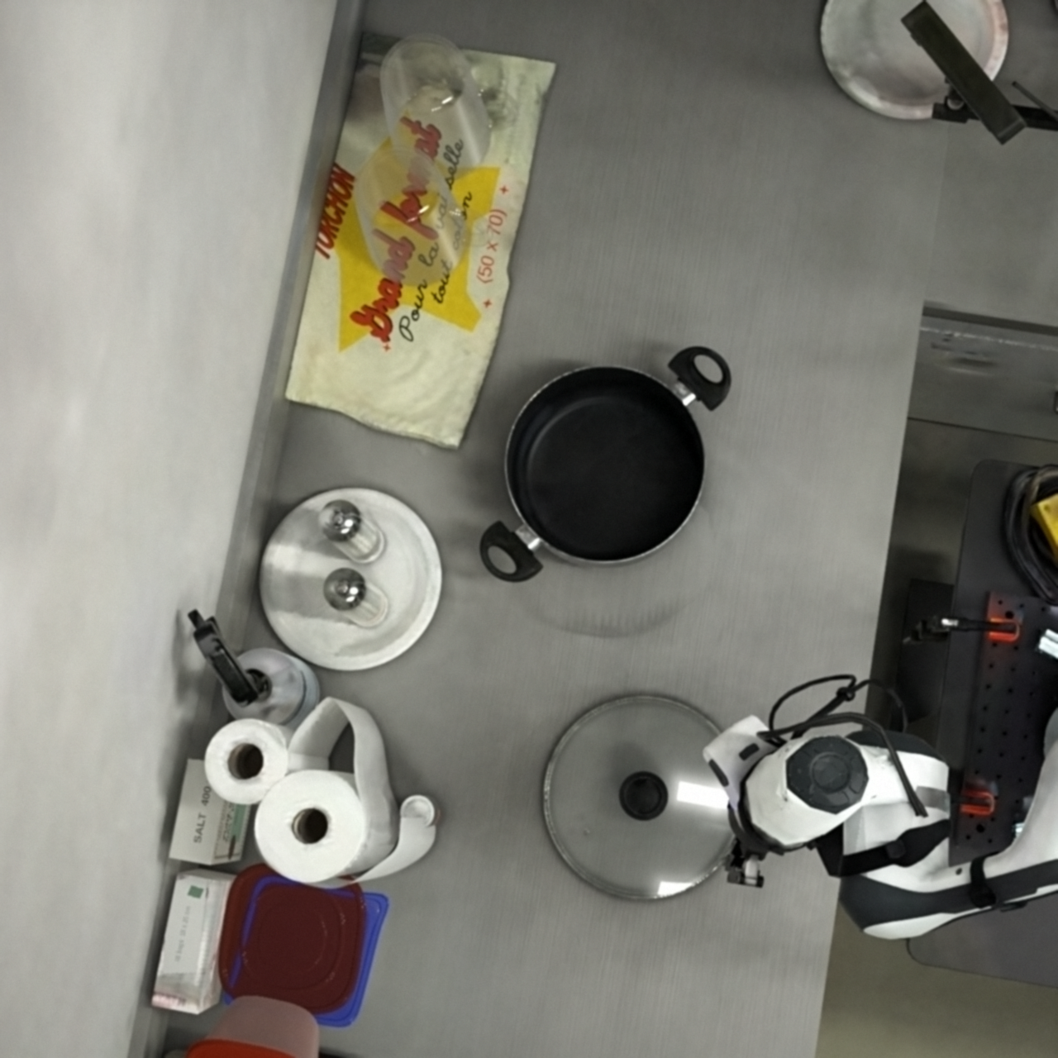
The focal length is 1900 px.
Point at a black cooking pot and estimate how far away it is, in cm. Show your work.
Location: (617, 462)
Endpoints: (509, 437), (701, 490)
Apparent span = sqrt((701 - 509)**2 + (490 - 437)**2) = 199 px
Actual span ~ 25.0 cm
Depth = focal length * actual span / apparent span = 1900 * 25.0 / 199 = 238.7 cm
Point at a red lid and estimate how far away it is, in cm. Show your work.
Location: (290, 950)
Endpoints: (222, 925), (361, 953)
Apparent span = sqrt((361 - 222)**2 + (953 - 925)**2) = 142 px
Actual span ~ 17.1 cm
Depth = focal length * actual span / apparent span = 1900 * 17.1 / 142 = 228.8 cm
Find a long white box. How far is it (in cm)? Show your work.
Location: (195, 928)
Endpoints: (183, 1011), (210, 870)
Apparent span = sqrt((210 - 183)**2 + (1011 - 870)**2) = 144 px
Actual span ~ 17.1 cm
Depth = focal length * actual span / apparent span = 1900 * 17.1 / 144 = 225.6 cm
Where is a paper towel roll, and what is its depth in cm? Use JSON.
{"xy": [355, 807], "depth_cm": 208.4}
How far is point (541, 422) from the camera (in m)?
2.40
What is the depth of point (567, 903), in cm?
232.9
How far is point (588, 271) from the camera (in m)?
2.44
